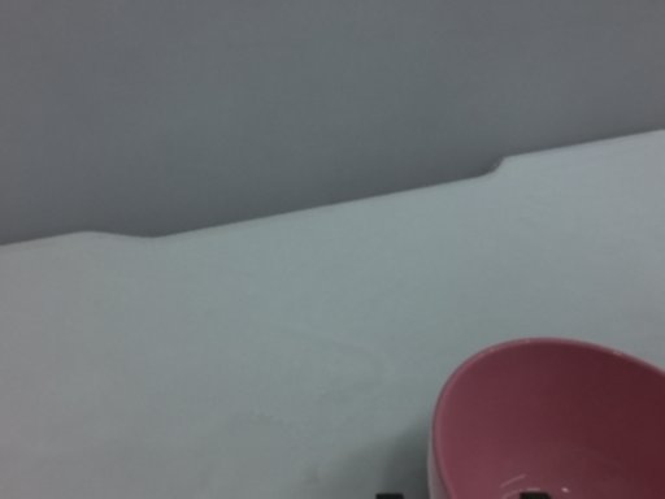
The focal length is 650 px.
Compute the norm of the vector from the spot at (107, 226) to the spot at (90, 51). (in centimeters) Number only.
13.1

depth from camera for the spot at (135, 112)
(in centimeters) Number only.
43.8

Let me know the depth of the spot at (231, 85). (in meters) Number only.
0.461

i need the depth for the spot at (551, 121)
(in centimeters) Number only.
65.3

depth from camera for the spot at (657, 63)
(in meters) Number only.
0.683

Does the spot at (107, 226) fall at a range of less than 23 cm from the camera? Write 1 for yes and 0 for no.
0

